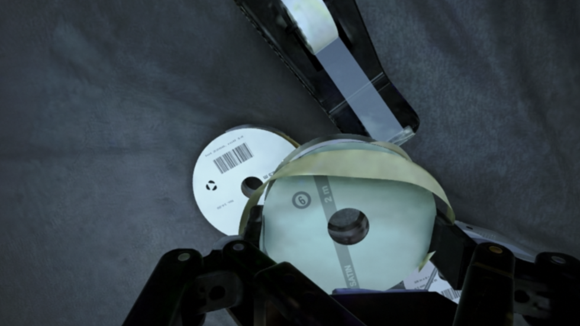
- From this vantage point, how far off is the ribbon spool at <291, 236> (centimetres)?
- ~14.8 centimetres
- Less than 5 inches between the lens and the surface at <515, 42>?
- no
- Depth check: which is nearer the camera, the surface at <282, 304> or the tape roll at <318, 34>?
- the surface at <282, 304>
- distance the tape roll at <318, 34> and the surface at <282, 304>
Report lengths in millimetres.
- ~154 millimetres
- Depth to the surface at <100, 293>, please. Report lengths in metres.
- ~0.308 metres
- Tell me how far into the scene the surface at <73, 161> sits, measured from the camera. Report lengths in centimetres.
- ~26.9 centimetres
